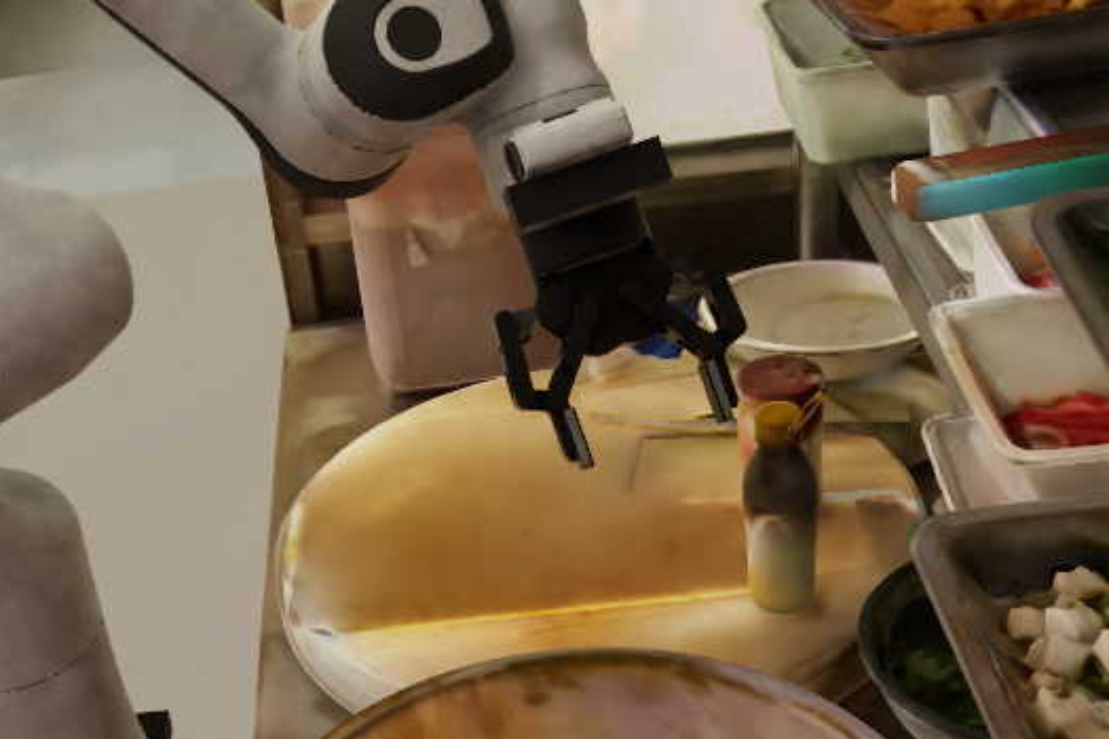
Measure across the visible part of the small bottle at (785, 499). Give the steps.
Actual size: about 5.2 cm
Endpoints: (741, 497), (819, 502)
Apparent size = sqrt((819 - 741)^2 + (502 - 497)^2) = 78 px
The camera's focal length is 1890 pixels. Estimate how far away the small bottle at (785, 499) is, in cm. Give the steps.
Distance = focal length * actual size / apparent size = 1890 * 5.2 / 78 = 126.0 cm
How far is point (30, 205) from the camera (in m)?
1.01
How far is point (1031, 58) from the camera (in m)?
1.08
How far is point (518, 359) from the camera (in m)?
1.11
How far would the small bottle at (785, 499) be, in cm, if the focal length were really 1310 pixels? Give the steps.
Distance = focal length * actual size / apparent size = 1310 * 5.2 / 78 = 87.3 cm
